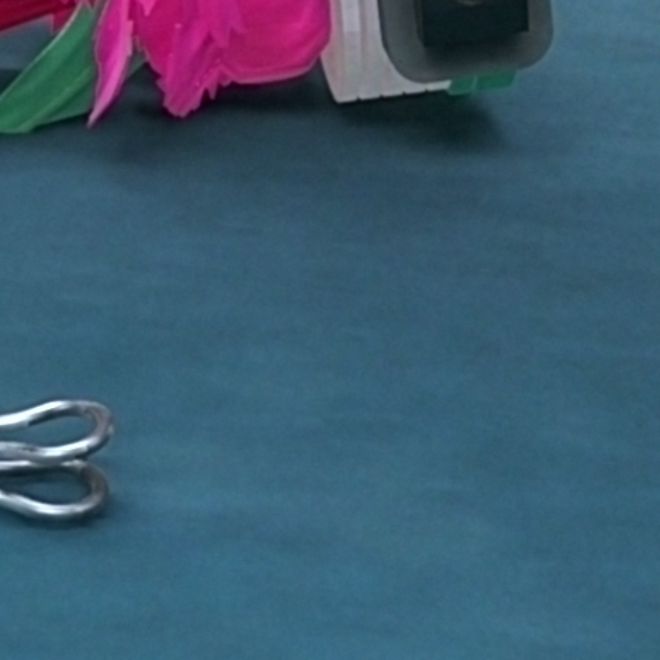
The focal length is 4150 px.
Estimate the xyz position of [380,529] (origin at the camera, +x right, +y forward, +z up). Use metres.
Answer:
(0.005, 0.424, -0.020)

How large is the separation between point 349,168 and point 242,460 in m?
0.12

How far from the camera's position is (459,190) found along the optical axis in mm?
544

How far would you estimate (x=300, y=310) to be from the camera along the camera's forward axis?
0.49 meters

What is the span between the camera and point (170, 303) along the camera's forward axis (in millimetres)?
488

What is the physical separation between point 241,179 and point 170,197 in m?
0.01

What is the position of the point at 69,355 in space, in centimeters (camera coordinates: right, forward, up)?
(-2.9, 46.7, -0.3)

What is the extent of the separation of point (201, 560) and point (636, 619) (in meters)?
0.04

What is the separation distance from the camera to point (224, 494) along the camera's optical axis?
42.9cm

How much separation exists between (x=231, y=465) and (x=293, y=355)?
3.8cm

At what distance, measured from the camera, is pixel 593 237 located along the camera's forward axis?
530 mm

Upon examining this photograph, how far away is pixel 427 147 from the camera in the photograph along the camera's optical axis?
563 millimetres

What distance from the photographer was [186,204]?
52.7cm

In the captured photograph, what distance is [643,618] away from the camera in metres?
0.41

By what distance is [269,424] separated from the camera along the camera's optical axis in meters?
0.45

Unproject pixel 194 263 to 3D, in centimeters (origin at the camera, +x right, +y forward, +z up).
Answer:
(-1.6, 50.4, 0.8)
